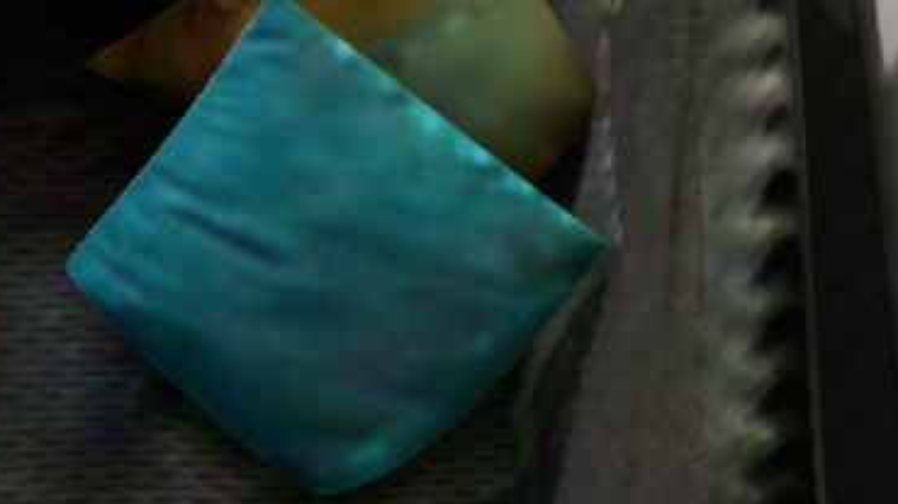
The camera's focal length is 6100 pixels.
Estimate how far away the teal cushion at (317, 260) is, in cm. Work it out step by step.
Real size ≈ 30.1 cm
Endpoints: (165, 143), (488, 391)
Size in pixels = √((488 - 165)² + (391 - 143)²) = 407 px
Depth = focal length · real size / size in pixels = 6100 · 30.1 / 407 = 451.1 cm
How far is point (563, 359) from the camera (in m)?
4.555
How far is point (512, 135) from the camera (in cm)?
455.5
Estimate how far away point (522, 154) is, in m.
4.558
